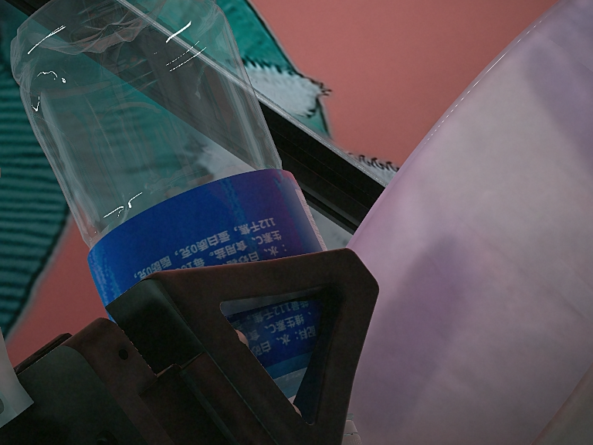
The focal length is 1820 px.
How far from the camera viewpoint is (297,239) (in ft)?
1.562

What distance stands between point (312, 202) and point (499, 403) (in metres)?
0.476

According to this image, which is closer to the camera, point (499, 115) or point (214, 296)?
point (214, 296)

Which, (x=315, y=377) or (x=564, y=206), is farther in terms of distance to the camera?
(x=564, y=206)

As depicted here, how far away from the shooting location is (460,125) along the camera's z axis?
699mm

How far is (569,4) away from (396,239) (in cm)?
11.7

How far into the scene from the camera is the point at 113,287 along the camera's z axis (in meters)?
0.478

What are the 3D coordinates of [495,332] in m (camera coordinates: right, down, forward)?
(0.078, 0.043, 0.715)

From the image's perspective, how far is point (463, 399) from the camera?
708 mm

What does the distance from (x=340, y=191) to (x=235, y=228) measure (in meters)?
0.697

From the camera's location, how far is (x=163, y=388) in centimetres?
40.6

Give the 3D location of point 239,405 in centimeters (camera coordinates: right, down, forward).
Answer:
(-1.3, 4.2, 41.4)

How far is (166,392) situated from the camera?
0.406m

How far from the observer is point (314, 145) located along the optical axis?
1161 mm

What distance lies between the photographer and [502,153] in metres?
0.700

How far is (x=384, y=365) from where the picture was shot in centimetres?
70.4

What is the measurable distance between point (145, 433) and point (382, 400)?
1.015ft

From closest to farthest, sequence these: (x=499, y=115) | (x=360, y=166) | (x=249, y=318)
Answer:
(x=249, y=318) < (x=499, y=115) < (x=360, y=166)

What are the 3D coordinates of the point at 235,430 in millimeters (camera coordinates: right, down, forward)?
(-14, 47, 410)

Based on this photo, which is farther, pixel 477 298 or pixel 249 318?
pixel 477 298

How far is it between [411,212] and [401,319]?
0.042 metres

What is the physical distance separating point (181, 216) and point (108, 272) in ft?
0.089

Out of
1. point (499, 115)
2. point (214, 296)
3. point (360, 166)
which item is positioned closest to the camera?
point (214, 296)
